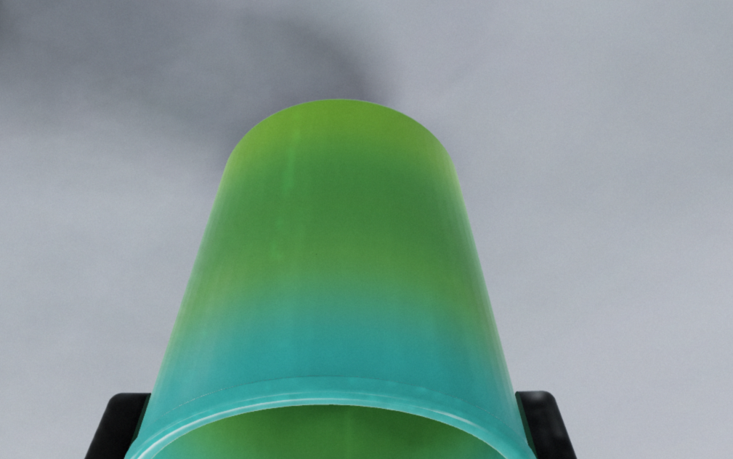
Question: Straight-line distance, point (726, 158) to point (620, 294) in cm? Use a full sentence.
Answer: The vector from point (726, 158) to point (620, 294) has a length of 5.5 centimetres.

Question: How much more distant from the viewpoint is point (173, 295) than point (38, 161) in cm? Use a full sentence.
Answer: The additional distance from the camera to point (173, 295), beyond point (38, 161), is 3.8 centimetres.

Question: Give me the difference in range between point (620, 294) and point (466, 310), the first being farther. Answer in cm. Use a full sentence.
Answer: The depth gap between point (466, 310) and the farther point (620, 294) is 11.5 centimetres.

Question: I need to know if point (726, 158) is closer than 8.7 centimetres to the camera.
Answer: nope

